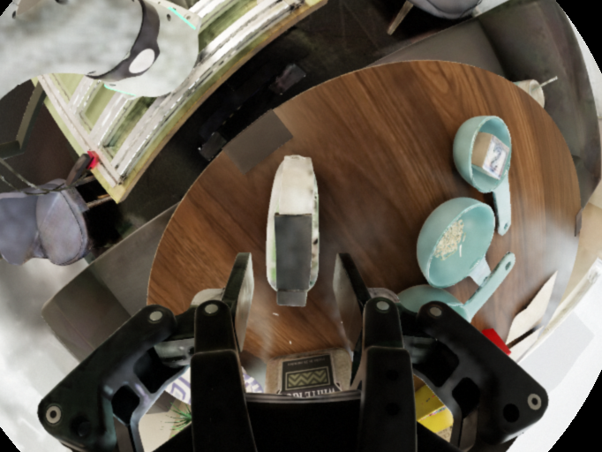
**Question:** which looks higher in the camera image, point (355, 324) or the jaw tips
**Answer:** In the camera image, the jaw tips appear higher than point (355, 324).

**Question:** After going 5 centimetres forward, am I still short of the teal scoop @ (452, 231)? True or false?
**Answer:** true

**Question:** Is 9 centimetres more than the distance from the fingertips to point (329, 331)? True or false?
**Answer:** false

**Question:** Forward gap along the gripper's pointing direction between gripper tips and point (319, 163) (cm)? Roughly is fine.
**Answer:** About 8 centimetres along the axis.

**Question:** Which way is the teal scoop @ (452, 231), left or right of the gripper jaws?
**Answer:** Right.

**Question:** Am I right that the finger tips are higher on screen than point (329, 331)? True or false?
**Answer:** True.

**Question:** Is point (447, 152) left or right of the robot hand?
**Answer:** Confirmed: right.

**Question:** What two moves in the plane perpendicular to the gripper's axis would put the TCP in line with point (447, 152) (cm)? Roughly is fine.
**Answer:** Move 14 centimetres to the right and 6 centimetres up.

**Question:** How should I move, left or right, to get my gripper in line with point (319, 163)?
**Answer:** My answer: right.

